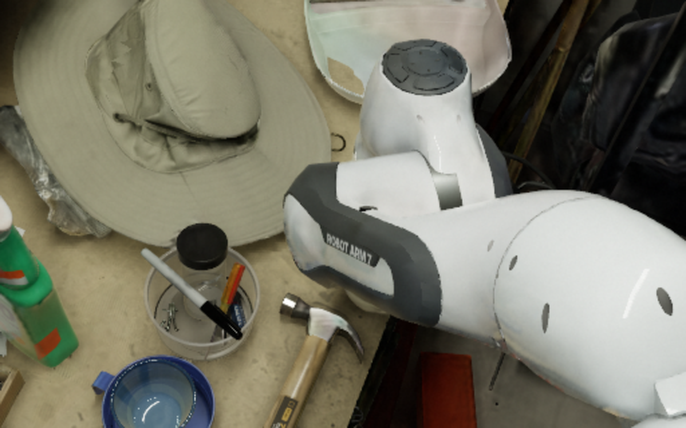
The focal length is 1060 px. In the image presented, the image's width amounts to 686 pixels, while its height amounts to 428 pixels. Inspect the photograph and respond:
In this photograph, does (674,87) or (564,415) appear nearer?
(674,87)

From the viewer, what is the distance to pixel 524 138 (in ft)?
6.808

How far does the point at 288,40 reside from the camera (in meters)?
1.304

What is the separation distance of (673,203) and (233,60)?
2.590 ft

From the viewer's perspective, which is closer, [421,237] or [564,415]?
[421,237]

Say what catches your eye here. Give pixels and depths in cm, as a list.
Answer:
- light blue container [141,400]: 104.2 cm
- hammer [307,363]: 106.8 cm
- orange case [456,400]: 196.8 cm
- translucent tub [209,352]: 105.5 cm
- marker [194,294]: 103.7 cm

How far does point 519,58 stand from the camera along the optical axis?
2232 mm

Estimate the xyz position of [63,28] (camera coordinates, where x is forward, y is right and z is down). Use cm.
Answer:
(116.6, -30.8, -20.5)

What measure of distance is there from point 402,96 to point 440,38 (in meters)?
0.521

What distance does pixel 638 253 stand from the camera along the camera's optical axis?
52.3 centimetres

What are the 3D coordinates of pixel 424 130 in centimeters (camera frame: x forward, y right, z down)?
(82.5, 6.3, -6.5)

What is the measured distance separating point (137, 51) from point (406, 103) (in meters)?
0.392

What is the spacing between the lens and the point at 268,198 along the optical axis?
1.143m

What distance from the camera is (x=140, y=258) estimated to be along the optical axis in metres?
1.136

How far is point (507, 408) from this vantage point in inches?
81.02

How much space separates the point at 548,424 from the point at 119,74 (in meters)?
1.254

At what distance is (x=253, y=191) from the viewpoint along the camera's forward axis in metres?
1.141

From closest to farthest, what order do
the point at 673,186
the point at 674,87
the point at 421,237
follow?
the point at 421,237 → the point at 674,87 → the point at 673,186
